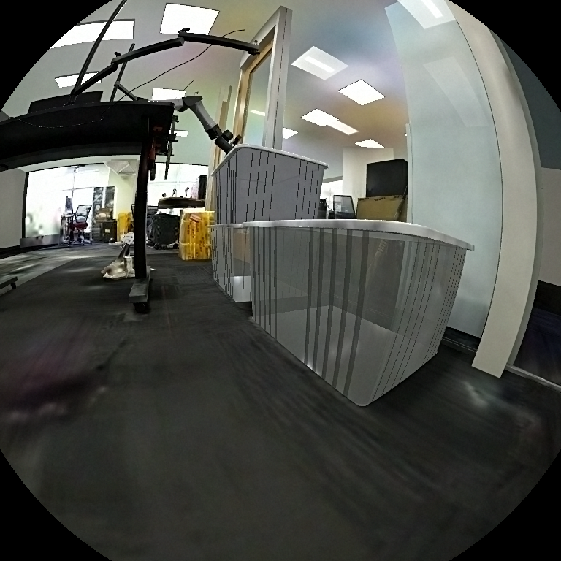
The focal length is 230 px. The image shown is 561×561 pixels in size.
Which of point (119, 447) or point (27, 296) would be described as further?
point (27, 296)

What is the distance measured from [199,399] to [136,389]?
0.427 feet

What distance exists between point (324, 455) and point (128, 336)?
565 mm

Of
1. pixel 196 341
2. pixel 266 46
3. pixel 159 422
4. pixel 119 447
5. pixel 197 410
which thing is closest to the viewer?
pixel 119 447

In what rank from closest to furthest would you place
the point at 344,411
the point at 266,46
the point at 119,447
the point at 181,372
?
the point at 119,447, the point at 344,411, the point at 181,372, the point at 266,46

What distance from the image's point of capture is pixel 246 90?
6.210ft

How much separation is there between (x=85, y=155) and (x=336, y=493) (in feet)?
5.257

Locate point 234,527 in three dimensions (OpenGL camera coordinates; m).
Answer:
(-0.049, -0.263, -0.132)

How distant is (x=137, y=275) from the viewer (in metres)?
0.856

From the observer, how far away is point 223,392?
1.225 ft

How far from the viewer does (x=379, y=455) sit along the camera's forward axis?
235mm

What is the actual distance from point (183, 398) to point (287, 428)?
189mm

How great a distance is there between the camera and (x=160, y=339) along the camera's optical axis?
0.535 metres

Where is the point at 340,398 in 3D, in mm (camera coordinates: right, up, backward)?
(112, -221, -374)

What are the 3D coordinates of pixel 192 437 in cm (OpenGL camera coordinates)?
(-13.0, -23.1, -25.9)

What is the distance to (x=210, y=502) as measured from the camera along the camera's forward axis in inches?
6.28

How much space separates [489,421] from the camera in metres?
0.234

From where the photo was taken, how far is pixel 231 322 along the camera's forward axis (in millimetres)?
700

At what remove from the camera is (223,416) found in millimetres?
314

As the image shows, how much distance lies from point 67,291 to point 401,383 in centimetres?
141.9

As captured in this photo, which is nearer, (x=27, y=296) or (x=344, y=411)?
(x=344, y=411)

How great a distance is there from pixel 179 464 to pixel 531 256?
78.5 cm

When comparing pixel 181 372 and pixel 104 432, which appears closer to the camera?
pixel 104 432
